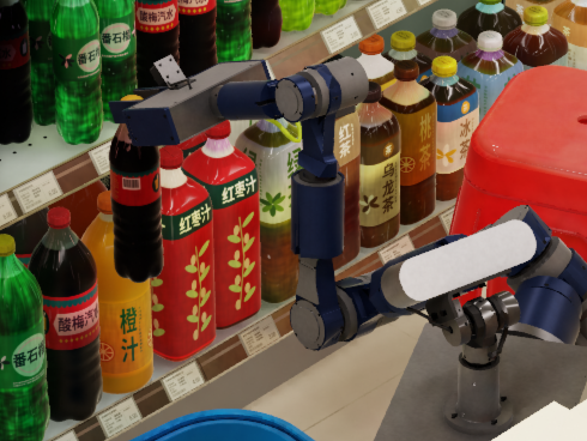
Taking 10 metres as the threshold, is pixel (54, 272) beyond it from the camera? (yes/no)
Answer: no
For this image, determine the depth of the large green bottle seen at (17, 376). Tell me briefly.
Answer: Roughly 4.30 metres from the viewpoint.
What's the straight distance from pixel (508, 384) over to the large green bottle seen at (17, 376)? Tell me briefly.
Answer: Best guess: 1.09 metres.
